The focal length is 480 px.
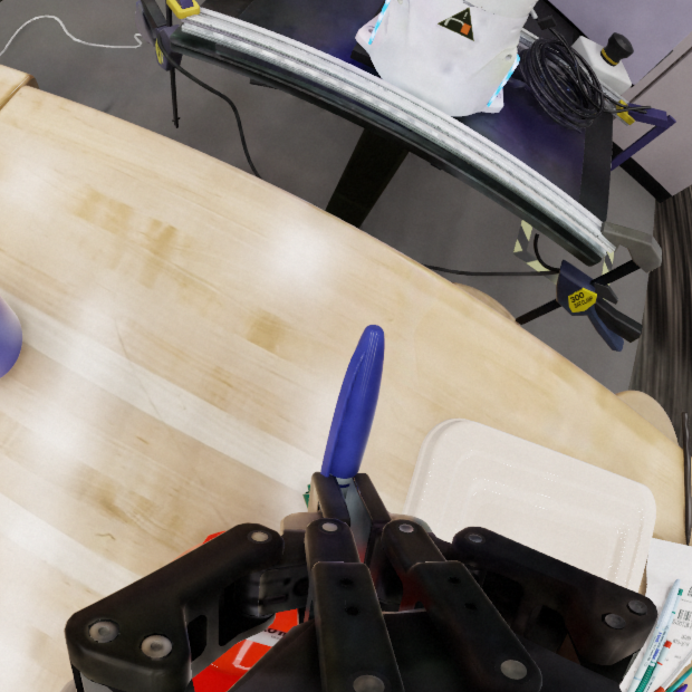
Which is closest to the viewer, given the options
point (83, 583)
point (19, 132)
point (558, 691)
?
point (558, 691)

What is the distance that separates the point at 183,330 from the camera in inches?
12.80

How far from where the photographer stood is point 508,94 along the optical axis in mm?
543

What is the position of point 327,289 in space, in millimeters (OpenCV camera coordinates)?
(-14, -43, 363)

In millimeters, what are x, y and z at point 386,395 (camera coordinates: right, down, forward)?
(31, 37, 356)

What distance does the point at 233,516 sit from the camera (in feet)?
1.003

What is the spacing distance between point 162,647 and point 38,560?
0.283 m

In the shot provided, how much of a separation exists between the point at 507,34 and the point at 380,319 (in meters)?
0.310

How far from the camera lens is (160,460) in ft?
0.985

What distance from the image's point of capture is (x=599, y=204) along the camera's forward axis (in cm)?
55.9

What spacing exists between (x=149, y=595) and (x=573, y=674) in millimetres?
84

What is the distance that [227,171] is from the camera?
0.364m

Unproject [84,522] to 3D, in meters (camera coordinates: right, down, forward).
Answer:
(-0.175, 0.121, 0.275)

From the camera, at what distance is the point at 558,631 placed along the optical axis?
10.5 cm

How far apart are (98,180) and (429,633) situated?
1.246ft

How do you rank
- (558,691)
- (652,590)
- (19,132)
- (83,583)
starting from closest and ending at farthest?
(558,691) < (83,583) < (19,132) < (652,590)

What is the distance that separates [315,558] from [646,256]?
0.540 meters

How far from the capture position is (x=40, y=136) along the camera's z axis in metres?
0.327

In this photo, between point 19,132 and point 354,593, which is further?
point 19,132

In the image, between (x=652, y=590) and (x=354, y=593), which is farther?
(x=652, y=590)

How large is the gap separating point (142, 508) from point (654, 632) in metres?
0.526

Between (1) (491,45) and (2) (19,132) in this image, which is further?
(1) (491,45)

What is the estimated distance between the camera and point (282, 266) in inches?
14.06
